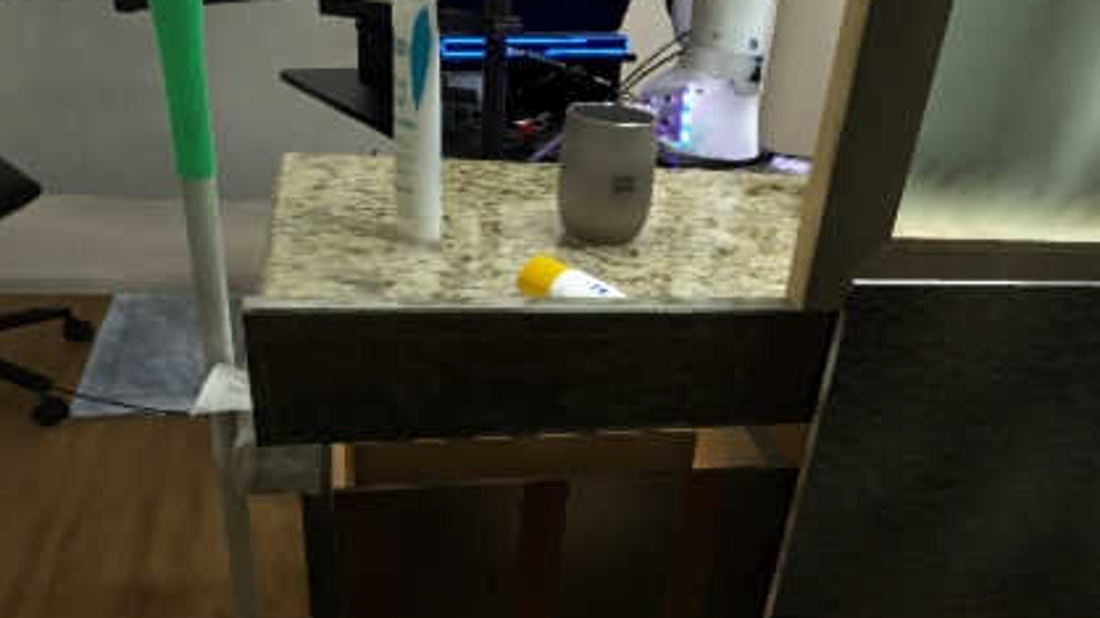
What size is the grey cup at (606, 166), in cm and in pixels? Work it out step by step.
Physical span ≈ 13.3 cm
Edge pixels: (600, 246), (612, 103)
Apparent span = sqrt((612 - 600)^2 + (246 - 103)^2) = 144 px
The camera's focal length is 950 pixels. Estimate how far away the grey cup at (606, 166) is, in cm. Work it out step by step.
Distance = focal length * physical span / apparent span = 950 * 13.3 / 144 = 87.7 cm
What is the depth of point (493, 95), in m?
1.349
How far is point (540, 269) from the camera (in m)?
0.712
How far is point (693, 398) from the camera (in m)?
0.591
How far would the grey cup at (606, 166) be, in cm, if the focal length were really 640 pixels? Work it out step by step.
Distance = focal length * physical span / apparent span = 640 * 13.3 / 144 = 59.1 cm
